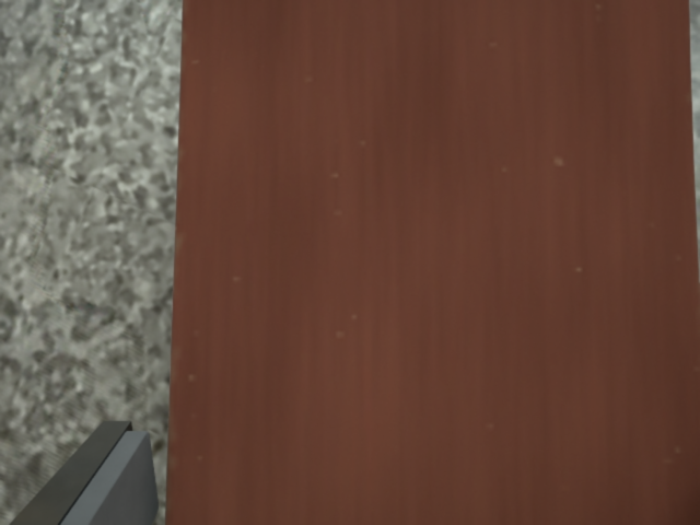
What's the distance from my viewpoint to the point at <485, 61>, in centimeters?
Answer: 7.2 cm
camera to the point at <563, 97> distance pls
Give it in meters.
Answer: 0.071 m
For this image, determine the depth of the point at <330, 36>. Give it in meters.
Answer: 0.074 m
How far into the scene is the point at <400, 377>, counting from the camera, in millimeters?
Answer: 70 mm
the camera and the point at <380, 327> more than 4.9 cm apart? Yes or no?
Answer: yes
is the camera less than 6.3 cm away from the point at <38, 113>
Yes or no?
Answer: no
